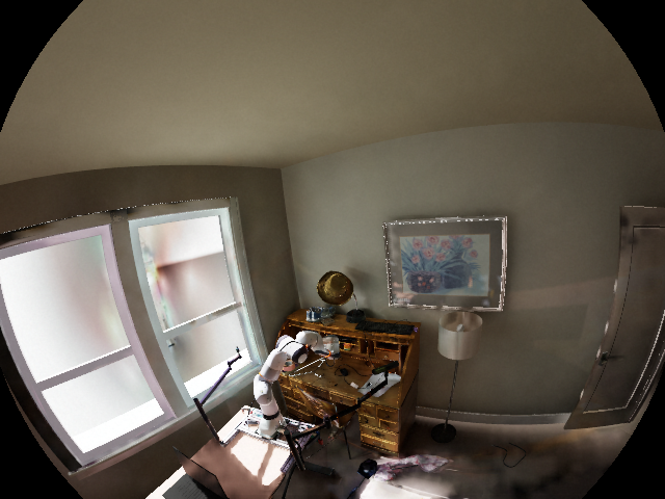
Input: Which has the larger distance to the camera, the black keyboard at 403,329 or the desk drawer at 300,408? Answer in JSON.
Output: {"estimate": "desk drawer"}
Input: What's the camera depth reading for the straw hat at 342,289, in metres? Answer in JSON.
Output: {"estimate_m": 1.86}
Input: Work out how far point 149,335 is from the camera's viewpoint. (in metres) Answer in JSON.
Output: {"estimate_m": 1.20}
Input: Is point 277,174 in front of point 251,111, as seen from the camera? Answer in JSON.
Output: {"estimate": false}
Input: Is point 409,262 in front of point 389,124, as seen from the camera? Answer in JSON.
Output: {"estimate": false}
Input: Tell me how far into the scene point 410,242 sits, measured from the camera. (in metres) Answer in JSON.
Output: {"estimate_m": 1.75}
